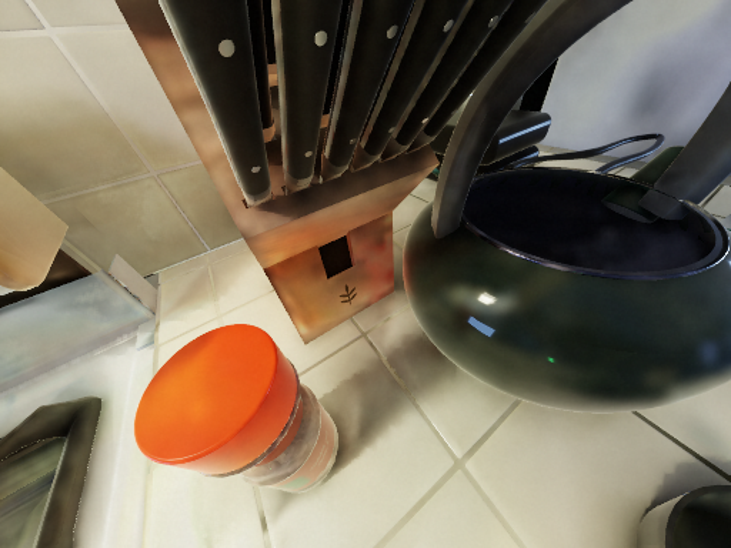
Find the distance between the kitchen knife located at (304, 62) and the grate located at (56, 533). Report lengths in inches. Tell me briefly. Best guess: 11.0 inches.
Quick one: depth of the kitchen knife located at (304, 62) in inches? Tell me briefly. Close to 1.7 inches.
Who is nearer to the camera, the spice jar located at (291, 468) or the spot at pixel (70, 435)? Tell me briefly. The spice jar located at (291, 468).
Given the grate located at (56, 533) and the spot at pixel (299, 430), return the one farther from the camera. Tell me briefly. the grate located at (56, 533)
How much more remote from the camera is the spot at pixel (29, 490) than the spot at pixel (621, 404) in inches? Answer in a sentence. The gap is 2.9 inches.
